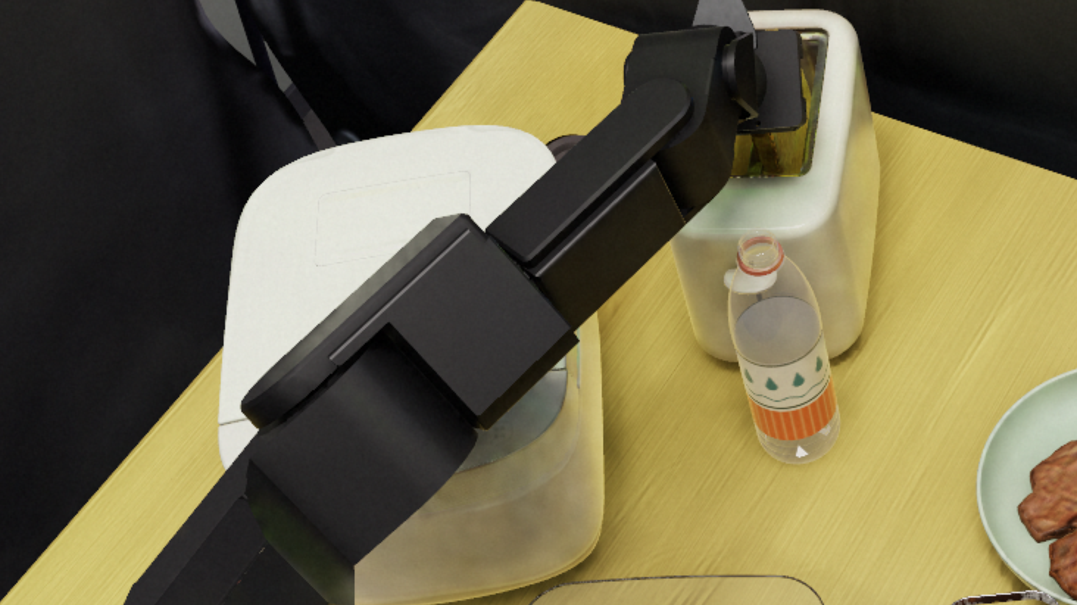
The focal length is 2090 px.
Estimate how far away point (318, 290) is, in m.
1.429
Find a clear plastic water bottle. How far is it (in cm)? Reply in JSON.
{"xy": [770, 278], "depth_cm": 138.4}
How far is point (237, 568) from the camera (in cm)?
102.0
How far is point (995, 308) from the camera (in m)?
1.597
